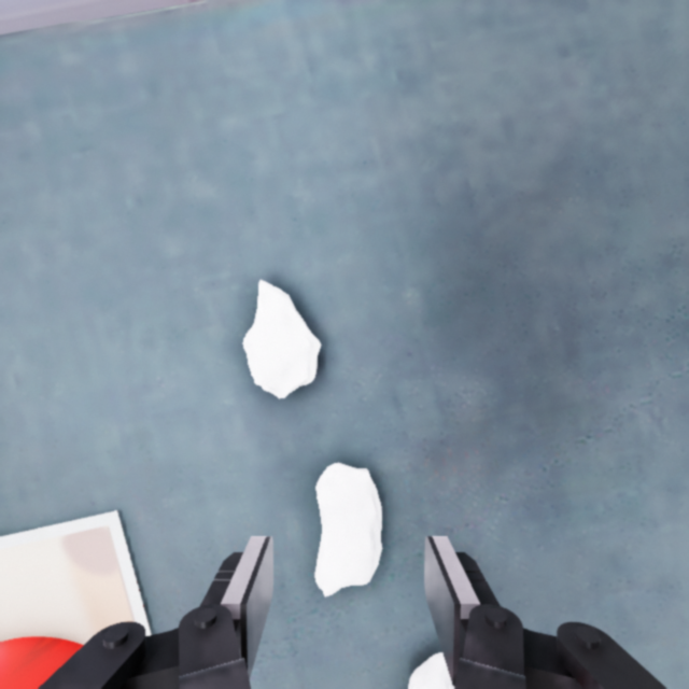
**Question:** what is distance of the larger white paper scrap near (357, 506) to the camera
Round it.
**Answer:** 7in

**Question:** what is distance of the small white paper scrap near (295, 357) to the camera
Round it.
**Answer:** 7in

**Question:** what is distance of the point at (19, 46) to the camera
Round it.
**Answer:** 7in

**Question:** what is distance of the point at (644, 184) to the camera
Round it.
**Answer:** 7in

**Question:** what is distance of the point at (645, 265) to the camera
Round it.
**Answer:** 7in

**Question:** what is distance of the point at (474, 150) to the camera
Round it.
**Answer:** 7in

